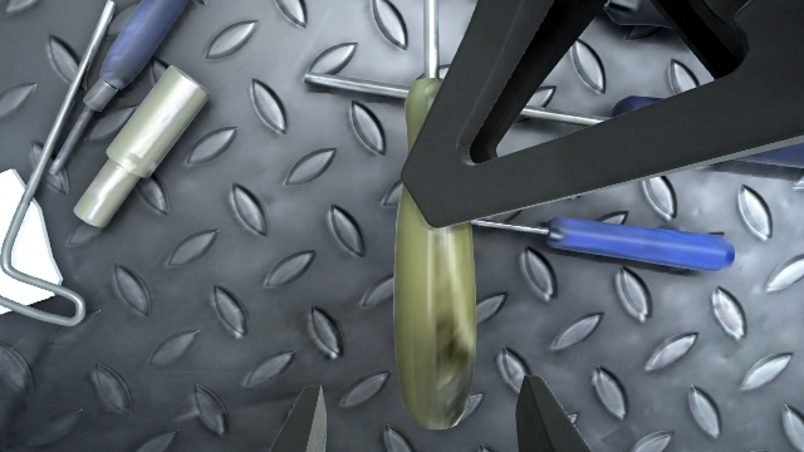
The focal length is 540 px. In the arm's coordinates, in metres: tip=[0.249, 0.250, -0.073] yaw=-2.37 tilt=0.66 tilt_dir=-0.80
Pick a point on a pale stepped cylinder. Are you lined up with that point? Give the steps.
Pale stepped cylinder: pixel (162, 133)
Spot straight below the gripper: (420, 386)
Offset right in the picture ≈ -0.106 m
Offset up in the picture ≈ 0.066 m
Picture right, in the arm's axes = (cos(yaw), sin(yaw)) = (cos(-2.37), sin(-2.37)) = (-0.717, -0.697)
Picture up, in the arm's axes = (-sin(yaw), cos(yaw)) = (0.697, -0.717)
Move = offset right × picture right + offset up × picture up = -0.106 × (-0.717, -0.697) + 0.066 × (0.697, -0.717) = (0.122, 0.027) m
Target = tip + move = (0.249, 0.250) + (0.122, 0.027) = (0.371, 0.277) m
Distance to move = √(0.122² + 0.027²) = 0.125 m
Lined up (within 0.02 m)? 0.125 ≥ 0.02, so no
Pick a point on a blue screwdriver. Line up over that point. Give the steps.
Blue screwdriver: pixel (141, 35)
Spot straight below the gripper: (420, 386)
Offset right in the picture ≈ -0.115 m
Offset up in the picture ≈ 0.108 m
Picture right, in the arm's axes = (cos(yaw), sin(yaw)) = (cos(-2.37), sin(-2.37)) = (-0.717, -0.697)
Picture up, in the arm's axes = (-sin(yaw), cos(yaw)) = (0.697, -0.717)
Move = offset right × picture right + offset up × picture up = -0.115 × (-0.717, -0.697) + 0.108 × (0.697, -0.717) = (0.158, 0.003) m
Target = tip + move = (0.249, 0.250) + (0.158, 0.003) = (0.407, 0.253) m
Distance to move = √(0.158² + 0.003²) = 0.158 m
Already lined up (within 0.02 m)? 0.158 ≥ 0.02, so no
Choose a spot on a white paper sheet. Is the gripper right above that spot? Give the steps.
White paper sheet: pixel (23, 256)
Spot straight below the gripper: (420, 386)
Offset right in the picture ≈ -0.176 m
Offset up in the picture ≈ 0.012 m
Picture right, in the arm's axes = (cos(yaw), sin(yaw)) = (cos(-2.37), sin(-2.37)) = (-0.717, -0.697)
Picture up, in the arm's axes = (-sin(yaw), cos(yaw)) = (0.697, -0.717)
Move = offset right × picture right + offset up × picture up = -0.176 × (-0.717, -0.697) + 0.012 × (0.697, -0.717) = (0.135, 0.114) m
Target = tip + move = (0.249, 0.250) + (0.135, 0.114) = (0.384, 0.364) m
Distance to move = √(0.135² + 0.114²) = 0.177 m
Lined up (within 0.02 m)? 0.177 ≥ 0.02, so no
